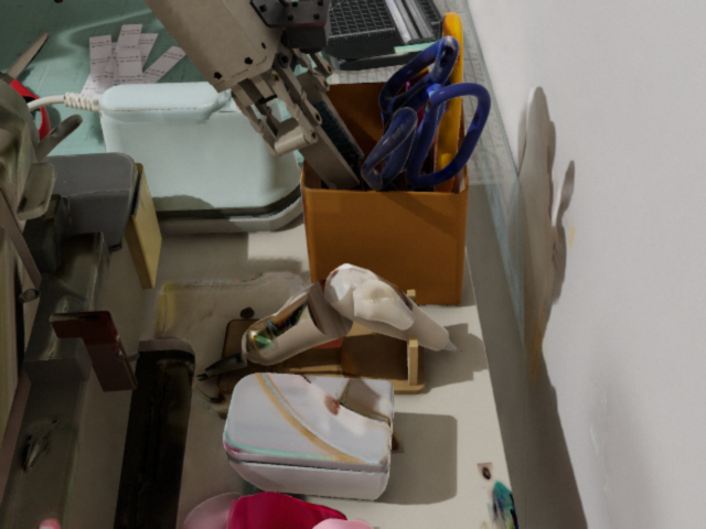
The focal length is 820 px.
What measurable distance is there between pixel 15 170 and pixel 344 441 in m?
0.254

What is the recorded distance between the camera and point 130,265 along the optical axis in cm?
61.8

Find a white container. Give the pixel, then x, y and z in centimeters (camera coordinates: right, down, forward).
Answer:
(331, 417), at (-1.3, 9.5, 50.9)

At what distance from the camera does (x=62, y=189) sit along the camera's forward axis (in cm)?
60.9

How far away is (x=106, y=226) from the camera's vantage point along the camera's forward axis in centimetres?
57.8

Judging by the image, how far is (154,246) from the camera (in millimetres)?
667

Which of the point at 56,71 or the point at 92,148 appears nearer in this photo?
the point at 92,148

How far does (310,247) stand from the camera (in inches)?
23.47

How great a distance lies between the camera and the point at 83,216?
1.923ft

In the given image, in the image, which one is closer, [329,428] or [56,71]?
[329,428]

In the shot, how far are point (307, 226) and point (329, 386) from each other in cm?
12.0

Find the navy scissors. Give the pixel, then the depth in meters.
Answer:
[460,162], 0.552 meters

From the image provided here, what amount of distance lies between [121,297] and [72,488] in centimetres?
16.9

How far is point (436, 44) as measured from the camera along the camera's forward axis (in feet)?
1.823

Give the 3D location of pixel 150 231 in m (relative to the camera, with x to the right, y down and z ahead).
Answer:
(-0.161, -0.026, 0.654)

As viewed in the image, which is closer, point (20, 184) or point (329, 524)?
point (329, 524)

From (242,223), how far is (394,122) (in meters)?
0.244

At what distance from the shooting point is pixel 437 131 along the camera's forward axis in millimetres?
591

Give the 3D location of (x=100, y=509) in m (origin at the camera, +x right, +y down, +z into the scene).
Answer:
(-0.152, 0.148, 0.497)
